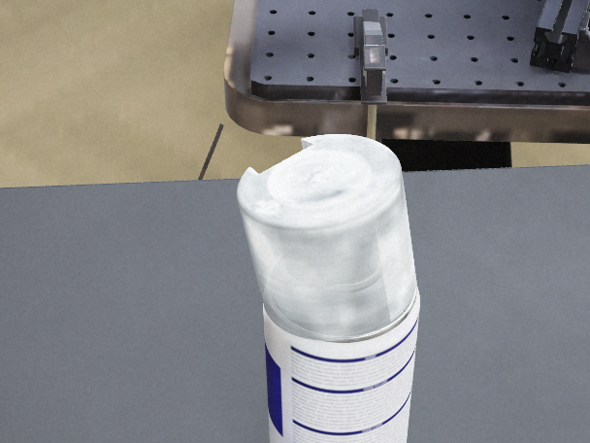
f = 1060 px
| the surface at (361, 363) depth (from camera) | 383 mm. |
| the surface at (473, 187) depth (from camera) | 700 mm. |
| the surface at (195, 409) depth (from camera) | 564 mm. |
| the surface at (401, 39) depth (from camera) | 795 mm. |
| the surface at (573, 338) depth (from camera) | 598 mm. |
| the surface at (551, 91) depth (from camera) | 746 mm. |
| the surface at (551, 91) to the surface at (361, 363) dist | 421 mm. |
